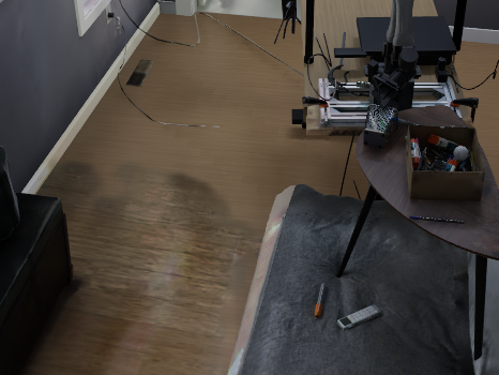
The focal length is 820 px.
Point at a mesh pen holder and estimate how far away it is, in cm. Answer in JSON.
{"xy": [379, 138], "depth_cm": 256.6}
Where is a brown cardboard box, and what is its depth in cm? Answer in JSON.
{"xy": [450, 185], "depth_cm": 233.2}
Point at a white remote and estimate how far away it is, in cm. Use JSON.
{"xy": [359, 316], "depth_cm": 263.5}
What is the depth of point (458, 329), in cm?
258.4
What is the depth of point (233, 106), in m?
4.552
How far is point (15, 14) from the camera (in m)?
3.599
